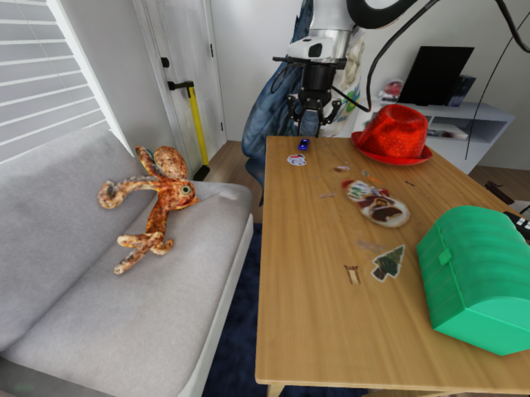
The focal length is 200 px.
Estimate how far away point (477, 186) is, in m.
0.446
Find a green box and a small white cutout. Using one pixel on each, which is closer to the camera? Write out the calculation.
Green box: pixel (493, 296), depth ~ 17.2 cm
Small white cutout: pixel (359, 190), depth ~ 42.0 cm
Depths: 17.2 < 42.0
Closer: green box
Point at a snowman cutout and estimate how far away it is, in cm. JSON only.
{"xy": [366, 203], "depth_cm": 39.2}
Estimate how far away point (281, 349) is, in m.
0.213
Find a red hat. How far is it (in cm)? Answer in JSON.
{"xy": [401, 147], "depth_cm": 49.1}
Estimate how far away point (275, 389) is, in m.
0.512
